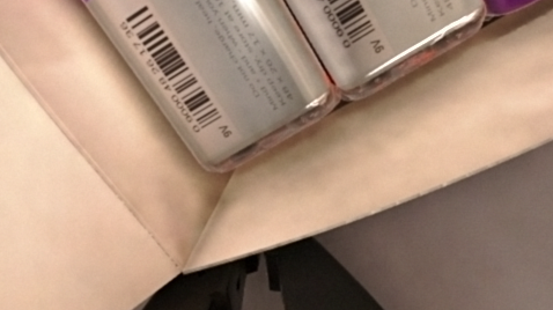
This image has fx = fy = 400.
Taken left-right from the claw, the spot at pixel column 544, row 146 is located 0.040 m right.
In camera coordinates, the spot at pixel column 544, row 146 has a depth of 0.081 m.
